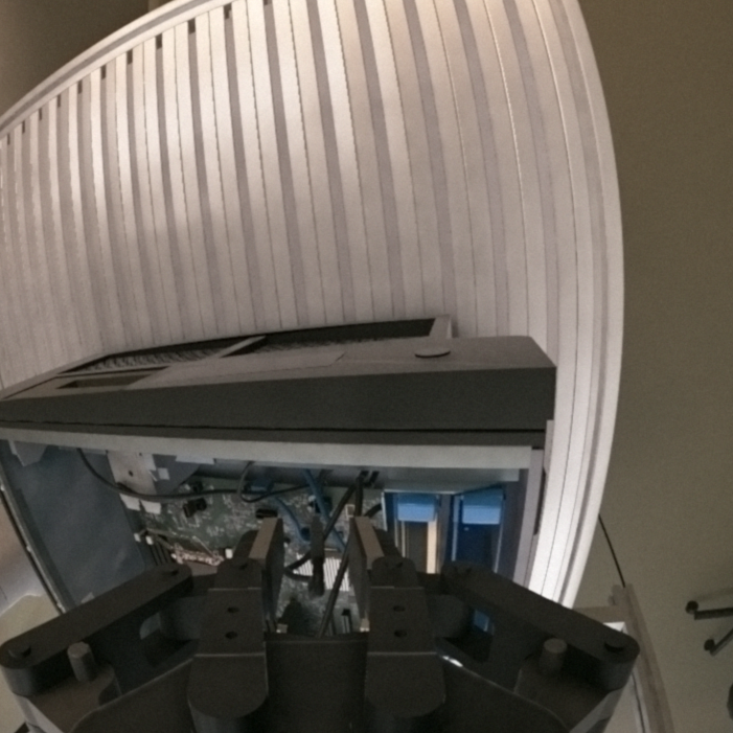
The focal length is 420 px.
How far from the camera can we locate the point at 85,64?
326 millimetres

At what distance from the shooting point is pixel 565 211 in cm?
27.8

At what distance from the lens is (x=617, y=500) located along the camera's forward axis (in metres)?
1.133

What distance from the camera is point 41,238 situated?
38.7 centimetres

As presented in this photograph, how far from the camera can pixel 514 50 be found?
251 millimetres

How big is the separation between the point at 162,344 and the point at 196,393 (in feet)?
0.737

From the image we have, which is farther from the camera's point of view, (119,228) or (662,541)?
(662,541)

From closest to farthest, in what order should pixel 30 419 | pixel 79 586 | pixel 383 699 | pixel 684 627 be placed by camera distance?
pixel 383 699
pixel 30 419
pixel 79 586
pixel 684 627

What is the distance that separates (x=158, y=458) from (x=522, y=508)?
21.4cm

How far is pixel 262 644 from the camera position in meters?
0.061

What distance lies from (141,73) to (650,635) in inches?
85.42

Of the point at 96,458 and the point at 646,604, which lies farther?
the point at 646,604

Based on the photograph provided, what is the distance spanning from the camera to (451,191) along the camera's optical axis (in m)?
0.294

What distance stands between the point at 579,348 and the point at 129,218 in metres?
0.423

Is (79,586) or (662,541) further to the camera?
(662,541)

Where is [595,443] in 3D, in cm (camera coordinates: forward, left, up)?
(32.4, -19.9, -6.2)

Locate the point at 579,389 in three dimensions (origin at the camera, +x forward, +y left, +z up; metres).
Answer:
(0.308, -0.171, -0.015)

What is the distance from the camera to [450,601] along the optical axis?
0.097 meters

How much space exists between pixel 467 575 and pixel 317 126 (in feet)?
1.067

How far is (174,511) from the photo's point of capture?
1.344ft

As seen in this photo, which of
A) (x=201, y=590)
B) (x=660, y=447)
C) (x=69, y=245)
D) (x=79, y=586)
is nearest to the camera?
(x=201, y=590)

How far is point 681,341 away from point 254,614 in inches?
51.43

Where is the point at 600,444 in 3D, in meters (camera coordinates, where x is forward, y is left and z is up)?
(0.314, -0.198, -0.061)
